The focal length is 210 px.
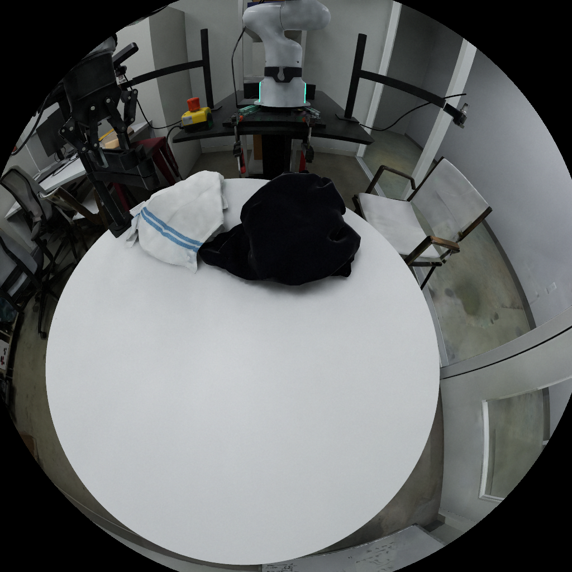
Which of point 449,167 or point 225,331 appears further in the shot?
point 449,167

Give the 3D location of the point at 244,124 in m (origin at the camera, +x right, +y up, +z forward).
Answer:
(-0.118, 0.463, 0.470)

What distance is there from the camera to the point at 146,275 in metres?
0.370

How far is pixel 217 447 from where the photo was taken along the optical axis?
9.18 inches

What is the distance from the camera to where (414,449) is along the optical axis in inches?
9.07

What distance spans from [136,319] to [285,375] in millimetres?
290

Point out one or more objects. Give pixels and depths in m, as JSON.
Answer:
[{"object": "white towel", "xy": [168, 214], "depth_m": 0.404}, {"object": "desk chair", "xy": [48, 282], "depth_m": 0.911}, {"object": "white chair", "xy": [437, 191], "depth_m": 0.835}, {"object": "black garment", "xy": [280, 232], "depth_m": 0.326}, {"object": "yellow emergency stop box", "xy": [195, 123], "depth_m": 0.443}]

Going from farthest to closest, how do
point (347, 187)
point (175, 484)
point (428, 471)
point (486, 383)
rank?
point (347, 187), point (428, 471), point (486, 383), point (175, 484)

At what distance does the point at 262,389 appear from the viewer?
28.5cm

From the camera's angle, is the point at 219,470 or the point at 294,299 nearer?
the point at 219,470

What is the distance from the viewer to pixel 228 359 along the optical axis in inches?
11.98

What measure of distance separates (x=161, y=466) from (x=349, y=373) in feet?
1.132

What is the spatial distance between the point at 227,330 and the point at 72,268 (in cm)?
195.9

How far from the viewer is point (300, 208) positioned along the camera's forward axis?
1.224 ft

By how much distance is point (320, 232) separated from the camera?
0.319 m

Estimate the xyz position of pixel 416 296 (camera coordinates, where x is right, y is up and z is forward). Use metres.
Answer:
(0.273, -0.023, 0.379)

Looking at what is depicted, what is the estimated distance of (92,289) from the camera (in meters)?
0.343

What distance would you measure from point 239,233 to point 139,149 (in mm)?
257
